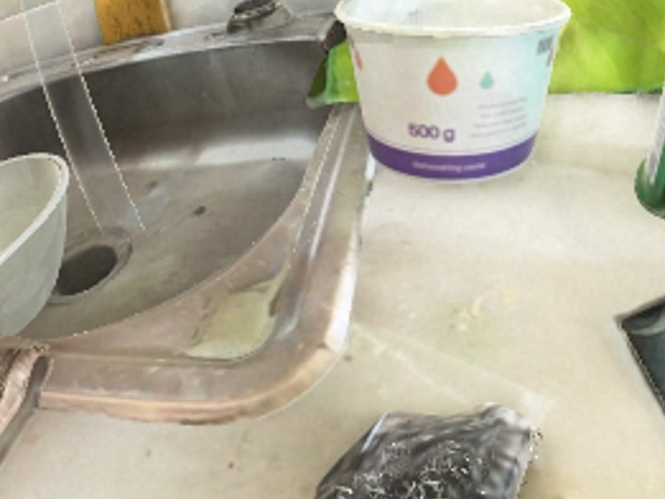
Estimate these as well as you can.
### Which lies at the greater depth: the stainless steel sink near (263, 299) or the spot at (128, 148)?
The spot at (128, 148)

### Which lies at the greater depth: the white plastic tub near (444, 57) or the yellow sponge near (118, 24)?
The yellow sponge

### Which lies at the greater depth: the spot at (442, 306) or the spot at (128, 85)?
The spot at (128, 85)

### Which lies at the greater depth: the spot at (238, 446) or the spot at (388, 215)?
The spot at (388, 215)

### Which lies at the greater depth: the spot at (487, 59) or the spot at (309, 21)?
The spot at (309, 21)

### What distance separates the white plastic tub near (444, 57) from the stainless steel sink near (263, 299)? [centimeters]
About 12.6 cm

